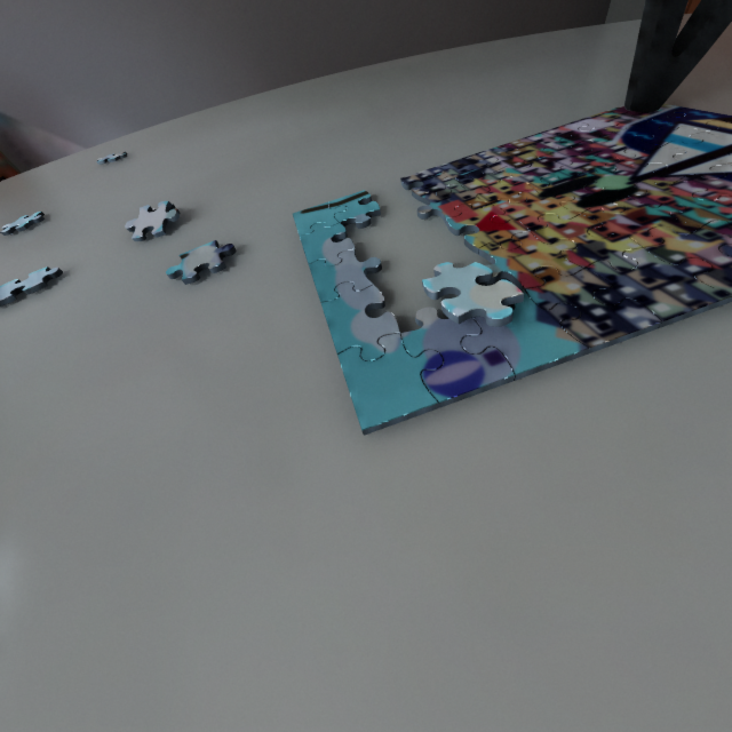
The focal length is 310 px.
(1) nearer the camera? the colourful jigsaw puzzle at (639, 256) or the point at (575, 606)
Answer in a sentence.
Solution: The point at (575, 606) is nearer the lens.
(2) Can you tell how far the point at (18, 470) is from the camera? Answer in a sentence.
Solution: I'd say 6.8 centimeters.
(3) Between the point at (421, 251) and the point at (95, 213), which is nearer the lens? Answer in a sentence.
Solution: That would be the point at (421, 251).
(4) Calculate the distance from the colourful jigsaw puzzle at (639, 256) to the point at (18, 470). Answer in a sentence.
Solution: That's roughly 14.4 centimeters.
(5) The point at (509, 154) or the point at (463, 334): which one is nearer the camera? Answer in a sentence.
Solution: The closer one is the point at (463, 334).
